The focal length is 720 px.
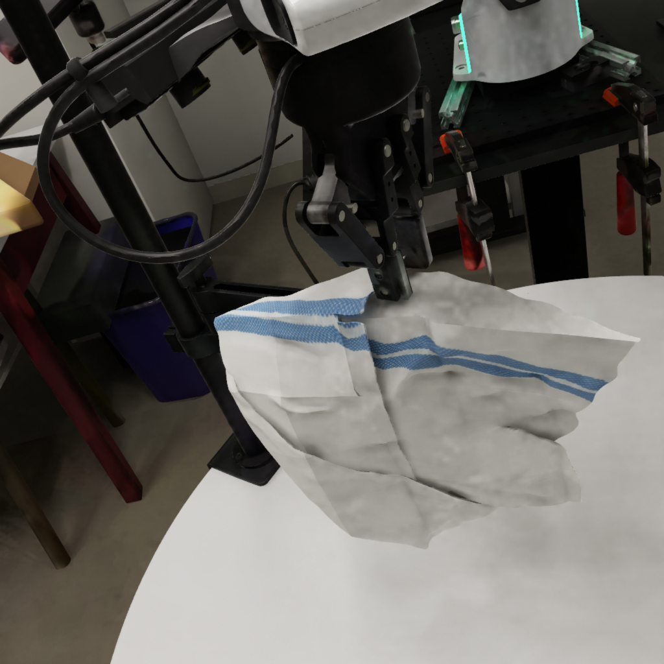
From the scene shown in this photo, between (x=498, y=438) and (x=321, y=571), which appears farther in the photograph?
(x=321, y=571)

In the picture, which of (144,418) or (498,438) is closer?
(498,438)

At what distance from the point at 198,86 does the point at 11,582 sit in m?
1.671

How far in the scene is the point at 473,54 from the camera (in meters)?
0.938

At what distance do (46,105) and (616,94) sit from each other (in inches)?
59.06

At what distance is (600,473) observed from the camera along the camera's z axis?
0.681 meters

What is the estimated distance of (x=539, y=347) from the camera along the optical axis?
1.310 feet

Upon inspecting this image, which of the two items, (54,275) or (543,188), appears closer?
(543,188)

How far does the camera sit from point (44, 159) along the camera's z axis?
0.301 meters

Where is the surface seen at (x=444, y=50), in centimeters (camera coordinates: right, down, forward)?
(17.9, -44.8, 114.5)

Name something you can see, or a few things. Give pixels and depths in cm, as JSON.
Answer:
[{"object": "black stand", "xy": [115, 174], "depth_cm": 58.6}, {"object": "towel", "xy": [446, 453], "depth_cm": 49.6}]

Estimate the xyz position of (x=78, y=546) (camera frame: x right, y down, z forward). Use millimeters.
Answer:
(-612, 516, 1736)

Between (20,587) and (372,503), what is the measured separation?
145.5 centimetres

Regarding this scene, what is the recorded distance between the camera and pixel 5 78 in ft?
5.934

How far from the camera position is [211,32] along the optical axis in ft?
1.138

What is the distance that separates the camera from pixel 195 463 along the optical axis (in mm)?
1833

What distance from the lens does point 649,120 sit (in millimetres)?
796

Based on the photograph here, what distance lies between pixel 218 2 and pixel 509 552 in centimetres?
50.8
